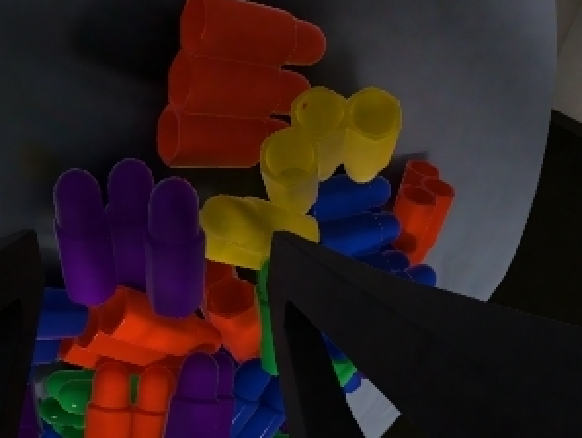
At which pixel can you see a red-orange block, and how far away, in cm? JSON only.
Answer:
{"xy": [233, 73], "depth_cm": 9.5}

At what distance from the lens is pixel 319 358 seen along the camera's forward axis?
0.243ft

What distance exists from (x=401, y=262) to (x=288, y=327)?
0.084m

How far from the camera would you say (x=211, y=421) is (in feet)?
0.381

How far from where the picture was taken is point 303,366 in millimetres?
73

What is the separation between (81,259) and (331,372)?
0.215 ft

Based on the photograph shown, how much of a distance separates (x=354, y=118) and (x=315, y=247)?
59 millimetres

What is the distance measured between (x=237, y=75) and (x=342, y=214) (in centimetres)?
6.5

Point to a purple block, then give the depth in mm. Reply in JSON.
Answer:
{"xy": [90, 237], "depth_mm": 96}

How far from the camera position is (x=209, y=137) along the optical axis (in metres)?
0.100

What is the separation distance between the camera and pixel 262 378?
0.142 metres

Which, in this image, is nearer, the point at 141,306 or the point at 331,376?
the point at 331,376

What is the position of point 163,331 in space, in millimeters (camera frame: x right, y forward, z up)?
(-33, 113, -31)

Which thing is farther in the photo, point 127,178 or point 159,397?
point 159,397

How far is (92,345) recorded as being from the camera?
0.364ft

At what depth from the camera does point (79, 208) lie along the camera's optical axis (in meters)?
0.092

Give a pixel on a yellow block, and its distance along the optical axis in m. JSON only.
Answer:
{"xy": [352, 126], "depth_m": 0.106}

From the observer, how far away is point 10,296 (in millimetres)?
59

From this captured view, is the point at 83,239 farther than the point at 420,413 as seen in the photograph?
Yes

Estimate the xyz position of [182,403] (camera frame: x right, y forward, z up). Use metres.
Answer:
(-0.027, 0.114, -0.053)
